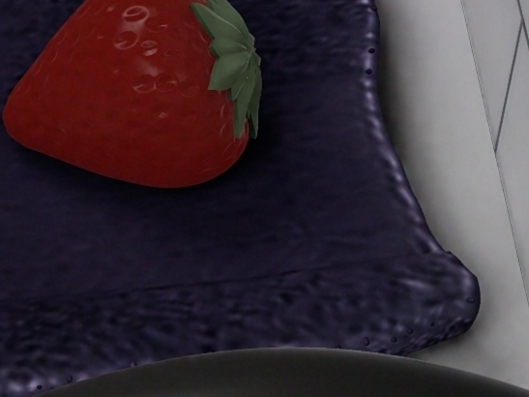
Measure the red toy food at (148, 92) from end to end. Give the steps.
Actual size ≈ 4.0 cm
Endpoints: (83, 168), (228, 2)
Size in pixels = √((228 − 83)² + (168 − 2)²) = 220 px
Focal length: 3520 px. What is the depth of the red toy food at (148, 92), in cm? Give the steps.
Depth = focal length × actual size ÷ size in pixels = 3520 × 4.0 ÷ 220 = 64.0 cm
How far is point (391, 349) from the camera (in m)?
0.632
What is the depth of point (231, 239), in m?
0.639
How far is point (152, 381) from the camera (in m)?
0.391
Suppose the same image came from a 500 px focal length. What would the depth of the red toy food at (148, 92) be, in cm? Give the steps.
Depth = focal length × actual size ÷ size in pixels = 500 × 4.0 ÷ 220 = 9.1 cm
